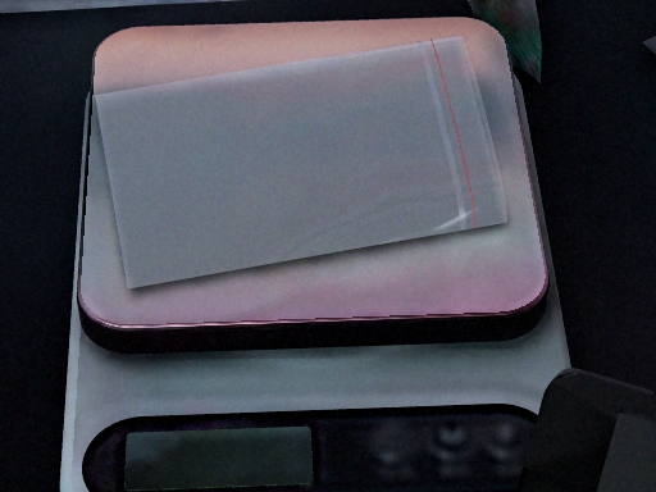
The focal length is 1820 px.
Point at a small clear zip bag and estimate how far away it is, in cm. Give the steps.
Location: (185, 151)
Edges: (110, 192), (489, 126)
Size in pixels = √((489 - 110)² + (192 - 126)²) = 385 px
True size ≈ 10.9 cm
Distance from the camera = focal length × true size / size in pixels = 1820 × 10.9 / 385 = 51.5 cm
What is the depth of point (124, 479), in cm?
46.2
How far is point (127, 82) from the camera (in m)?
0.543
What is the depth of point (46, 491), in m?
0.480
